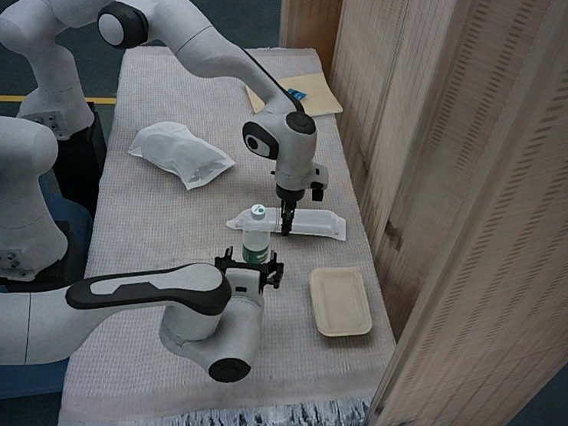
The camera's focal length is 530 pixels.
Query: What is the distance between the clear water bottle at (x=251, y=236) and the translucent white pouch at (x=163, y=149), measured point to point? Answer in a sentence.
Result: The distance from the clear water bottle at (x=251, y=236) to the translucent white pouch at (x=163, y=149) is 0.456 m.
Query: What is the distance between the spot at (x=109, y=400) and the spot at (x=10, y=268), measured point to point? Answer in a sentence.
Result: The distance from the spot at (x=109, y=400) to the spot at (x=10, y=268) is 0.409 m.
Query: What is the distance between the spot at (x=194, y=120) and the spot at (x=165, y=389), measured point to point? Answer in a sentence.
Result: The distance from the spot at (x=194, y=120) to the spot at (x=165, y=389) is 0.886 m.
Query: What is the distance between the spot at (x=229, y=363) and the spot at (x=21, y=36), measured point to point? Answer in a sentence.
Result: The distance from the spot at (x=229, y=363) to the spot at (x=21, y=36) is 0.954 m.
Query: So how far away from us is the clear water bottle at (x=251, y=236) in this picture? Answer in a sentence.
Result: From the viewpoint of this photo, the clear water bottle at (x=251, y=236) is 1.177 m away.
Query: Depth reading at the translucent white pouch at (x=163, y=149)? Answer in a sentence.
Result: The camera's distance to the translucent white pouch at (x=163, y=149) comes out to 1.473 m.
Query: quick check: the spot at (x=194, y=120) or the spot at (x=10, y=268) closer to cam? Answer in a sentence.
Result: Of the spot at (x=10, y=268) and the spot at (x=194, y=120), the one nearer the lens is the spot at (x=10, y=268).
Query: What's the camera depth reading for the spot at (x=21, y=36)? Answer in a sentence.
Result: In this image, the depth of the spot at (x=21, y=36) is roughly 1.284 m.
